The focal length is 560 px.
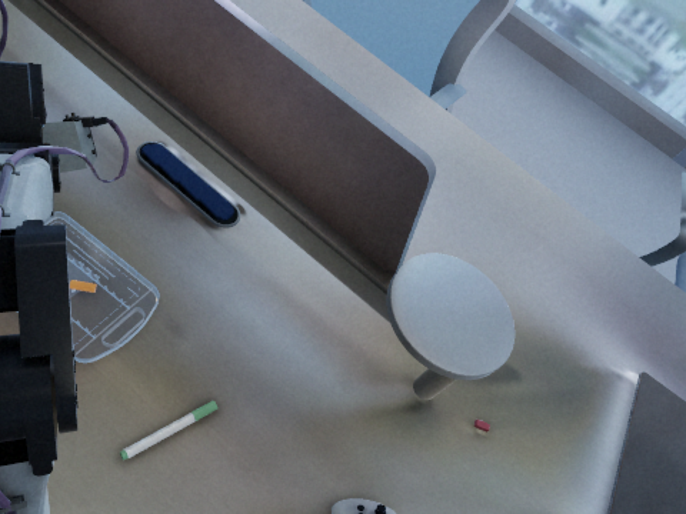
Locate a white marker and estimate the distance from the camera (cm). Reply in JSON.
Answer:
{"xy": [152, 441], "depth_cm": 67.0}

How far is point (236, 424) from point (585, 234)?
83.6cm

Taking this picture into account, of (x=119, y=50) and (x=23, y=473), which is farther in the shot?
(x=119, y=50)

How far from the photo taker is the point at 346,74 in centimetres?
121.8

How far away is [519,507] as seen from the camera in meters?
0.800

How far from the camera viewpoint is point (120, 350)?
0.726m

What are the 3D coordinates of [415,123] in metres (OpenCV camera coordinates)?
(0.153, -0.285, 1.205)

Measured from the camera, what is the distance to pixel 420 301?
0.748 m

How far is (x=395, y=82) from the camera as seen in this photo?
4.145 feet

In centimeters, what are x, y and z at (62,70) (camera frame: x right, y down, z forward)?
(-48.4, -32.1, 95.3)

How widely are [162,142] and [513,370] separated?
27.46 inches

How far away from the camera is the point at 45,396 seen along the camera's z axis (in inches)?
12.18

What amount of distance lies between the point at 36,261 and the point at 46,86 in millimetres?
751

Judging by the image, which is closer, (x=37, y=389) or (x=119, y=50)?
(x=37, y=389)

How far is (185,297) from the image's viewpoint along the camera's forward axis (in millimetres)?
799

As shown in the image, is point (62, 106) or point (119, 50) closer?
point (119, 50)

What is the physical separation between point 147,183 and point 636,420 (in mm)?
884

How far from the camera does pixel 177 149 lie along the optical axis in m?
0.945
